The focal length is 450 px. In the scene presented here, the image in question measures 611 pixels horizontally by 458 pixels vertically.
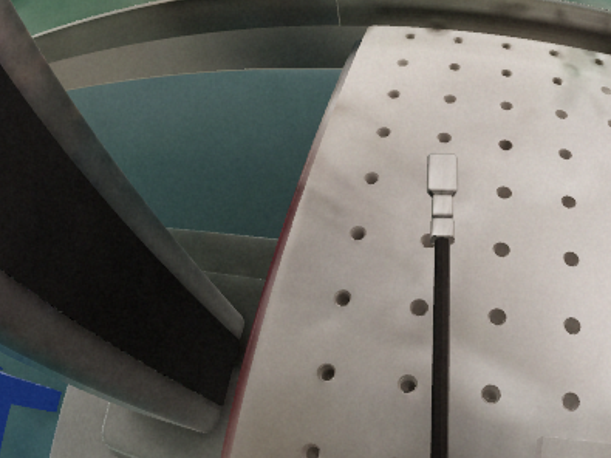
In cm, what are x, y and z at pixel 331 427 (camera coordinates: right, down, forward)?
(0.6, 5.8, 12.2)

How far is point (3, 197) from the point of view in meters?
0.24

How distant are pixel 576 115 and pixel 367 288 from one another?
123 millimetres

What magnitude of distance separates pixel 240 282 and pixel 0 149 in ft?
1.45

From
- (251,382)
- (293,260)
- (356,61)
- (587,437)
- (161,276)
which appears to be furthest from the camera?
(161,276)

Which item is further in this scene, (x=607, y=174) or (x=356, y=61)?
(x=356, y=61)

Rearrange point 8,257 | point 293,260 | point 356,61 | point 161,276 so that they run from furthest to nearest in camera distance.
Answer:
1. point 161,276
2. point 8,257
3. point 356,61
4. point 293,260

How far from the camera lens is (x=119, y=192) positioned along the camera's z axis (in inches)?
14.01

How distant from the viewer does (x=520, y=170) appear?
0.517 feet

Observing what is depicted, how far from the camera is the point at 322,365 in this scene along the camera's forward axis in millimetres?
134

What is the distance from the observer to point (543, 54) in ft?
0.64

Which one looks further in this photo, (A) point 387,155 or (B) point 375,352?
(A) point 387,155

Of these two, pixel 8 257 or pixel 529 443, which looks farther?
pixel 8 257

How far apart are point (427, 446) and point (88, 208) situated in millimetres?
297

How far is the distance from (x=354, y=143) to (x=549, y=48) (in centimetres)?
12.1

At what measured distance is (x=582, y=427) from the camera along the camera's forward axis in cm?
10.3

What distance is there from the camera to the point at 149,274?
39.7 centimetres

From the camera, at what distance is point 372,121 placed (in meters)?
0.19

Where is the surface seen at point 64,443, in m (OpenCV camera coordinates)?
(-0.419, 0.321, 0.615)

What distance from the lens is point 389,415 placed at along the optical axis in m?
0.12

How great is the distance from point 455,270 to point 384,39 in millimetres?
140

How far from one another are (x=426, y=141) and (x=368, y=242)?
0.171ft

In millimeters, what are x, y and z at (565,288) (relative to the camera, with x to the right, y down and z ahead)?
(84, 18, 128)
